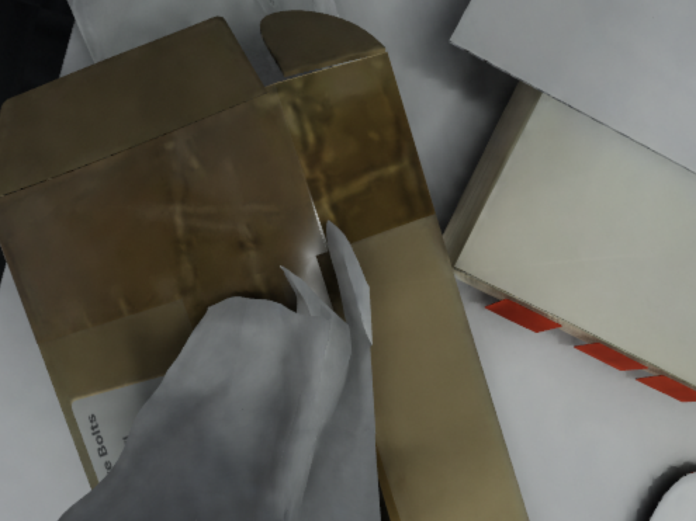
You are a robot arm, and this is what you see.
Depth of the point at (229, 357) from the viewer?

0.154m

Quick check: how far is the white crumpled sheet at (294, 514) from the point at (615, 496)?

0.210m

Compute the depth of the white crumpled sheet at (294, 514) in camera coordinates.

0.117m

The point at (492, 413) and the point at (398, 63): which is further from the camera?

the point at (398, 63)

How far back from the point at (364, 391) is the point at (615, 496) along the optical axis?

0.119m

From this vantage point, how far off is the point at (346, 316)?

0.165m

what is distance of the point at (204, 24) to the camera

0.173m

